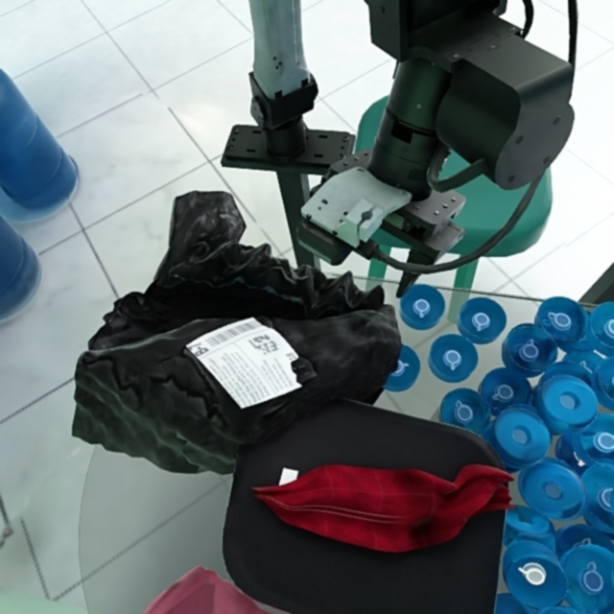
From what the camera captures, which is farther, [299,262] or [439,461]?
[299,262]

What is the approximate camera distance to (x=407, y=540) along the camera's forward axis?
42.9cm

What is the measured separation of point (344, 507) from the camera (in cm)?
44.7

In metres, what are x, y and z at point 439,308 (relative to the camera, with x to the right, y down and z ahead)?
(0.175, 0.002, 0.631)

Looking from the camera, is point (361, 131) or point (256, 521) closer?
point (256, 521)

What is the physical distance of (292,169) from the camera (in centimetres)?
76.3

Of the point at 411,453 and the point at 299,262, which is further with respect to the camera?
the point at 299,262

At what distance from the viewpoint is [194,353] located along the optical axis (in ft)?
1.571

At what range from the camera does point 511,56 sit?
0.881 ft

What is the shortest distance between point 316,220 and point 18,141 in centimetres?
113.2

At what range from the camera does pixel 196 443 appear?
496 millimetres

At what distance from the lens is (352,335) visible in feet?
1.721

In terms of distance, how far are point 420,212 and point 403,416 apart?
0.235 meters

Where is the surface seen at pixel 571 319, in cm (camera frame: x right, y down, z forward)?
(31.9, 1.6, 57.9)

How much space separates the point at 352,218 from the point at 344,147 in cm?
47.7

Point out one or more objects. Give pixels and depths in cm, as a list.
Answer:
- blue cap [414,308]: 62.1 cm
- black plastic bag [241,315]: 65.5 cm
- red cloth [365,498]: 43.9 cm

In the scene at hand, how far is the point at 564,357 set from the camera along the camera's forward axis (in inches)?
22.19

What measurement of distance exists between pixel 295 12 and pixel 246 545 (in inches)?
21.81
